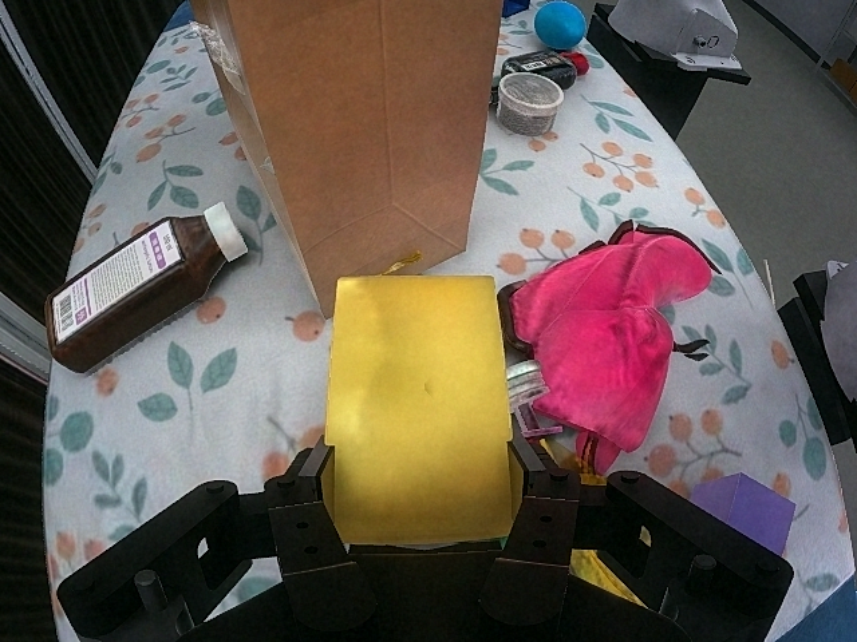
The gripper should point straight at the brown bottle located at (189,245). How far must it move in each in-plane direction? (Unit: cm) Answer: left: 15.2; up: 8.9
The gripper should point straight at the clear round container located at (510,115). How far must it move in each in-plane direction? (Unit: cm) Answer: right: 8.1; up: 21.0
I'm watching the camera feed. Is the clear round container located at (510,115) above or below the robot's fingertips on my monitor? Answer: above
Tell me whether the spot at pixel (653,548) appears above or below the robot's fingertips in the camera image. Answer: below
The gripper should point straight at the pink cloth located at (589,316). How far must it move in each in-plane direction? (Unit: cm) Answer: right: 9.9; up: 4.3
